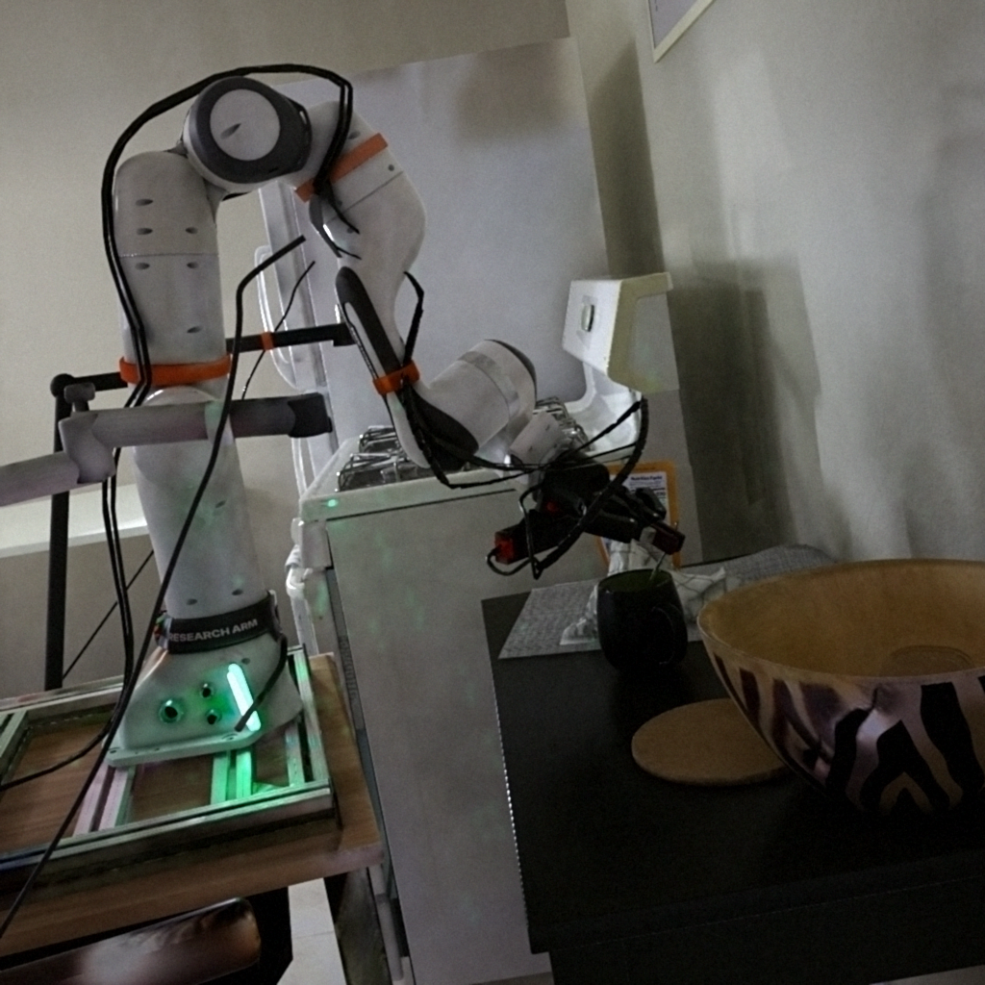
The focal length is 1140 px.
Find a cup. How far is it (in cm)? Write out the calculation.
Location: (640, 633)
Opposite edges: (633, 569), (648, 676)
Apparent span = √((648 - 633)² + (676 - 569)²) = 108 px
True span ≈ 13.3 cm
Depth = focal length × true span / apparent span = 1140 × 13.3 / 108 = 140.4 cm
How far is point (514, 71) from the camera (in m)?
2.472
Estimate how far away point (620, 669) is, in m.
1.314
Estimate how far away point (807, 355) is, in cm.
159.7
